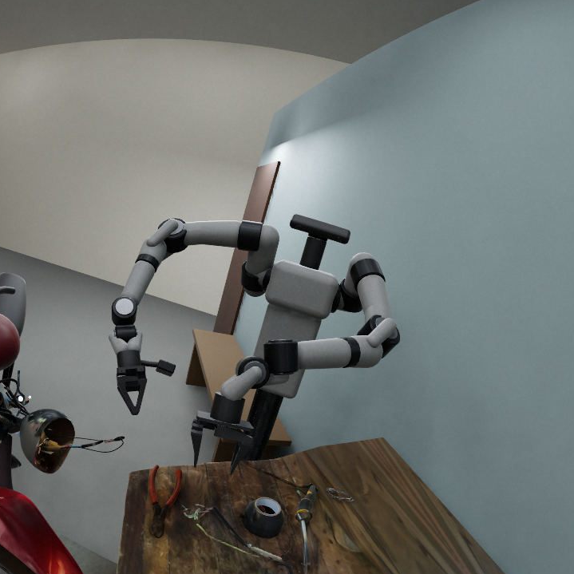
**State how much farther from the camera the surface at [121, 412] is than the black tape roll at pixel [251, 516]. (Unit: inches) Leave out the unit.**
63.7

**State how much farther from the camera the surface at [22, 458] is than the surface at [308, 342]. (Unit: inches) Leave out the unit.**
28.1

**State how much farther from the camera the surface at [106, 478] is than the surface at [334, 349]. (Unit: inches) Leave out the unit.**
33.5

**Which one is farther, camera-wise: the surface at [61, 509] or the surface at [144, 500]?**
surface at [61, 509]

**Find the distance between the surface at [144, 500] and the black tape roll at pixel [251, 516]. (Unit: inches) Leave out the unit.**
8.2

**Estimate the true distance between the surface at [308, 342] and the surface at [61, 509]. (Unit: inches) Leave out the unit.**
59.3

**Give an estimate of the distance between the surface at [334, 349] and the surface at [22, 458]. (Unit: inches) Leave out the unit.**
71.3

